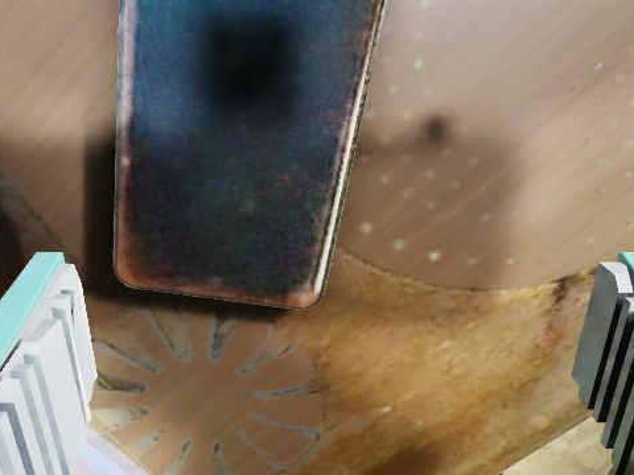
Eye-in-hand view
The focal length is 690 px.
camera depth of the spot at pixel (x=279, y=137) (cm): 21.1
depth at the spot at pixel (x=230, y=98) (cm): 20.5
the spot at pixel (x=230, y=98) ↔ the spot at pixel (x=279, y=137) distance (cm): 1.9
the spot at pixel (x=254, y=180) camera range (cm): 21.8
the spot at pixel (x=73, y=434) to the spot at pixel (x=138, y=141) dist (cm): 12.7
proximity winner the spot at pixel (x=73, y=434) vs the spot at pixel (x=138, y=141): spot at pixel (x=73, y=434)
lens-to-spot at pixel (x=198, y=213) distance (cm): 22.4
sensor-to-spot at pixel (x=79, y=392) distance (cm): 10.3
